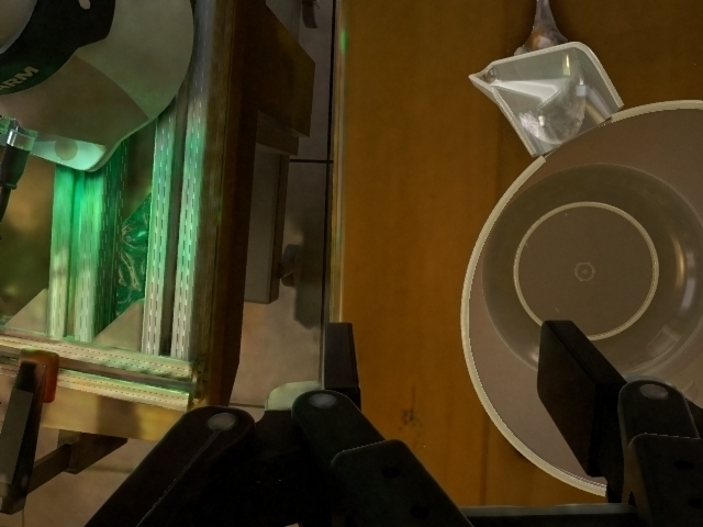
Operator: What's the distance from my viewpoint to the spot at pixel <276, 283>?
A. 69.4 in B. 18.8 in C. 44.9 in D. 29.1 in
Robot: C
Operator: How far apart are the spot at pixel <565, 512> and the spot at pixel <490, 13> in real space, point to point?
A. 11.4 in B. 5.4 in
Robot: A
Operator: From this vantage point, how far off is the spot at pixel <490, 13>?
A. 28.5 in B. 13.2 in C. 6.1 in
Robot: B
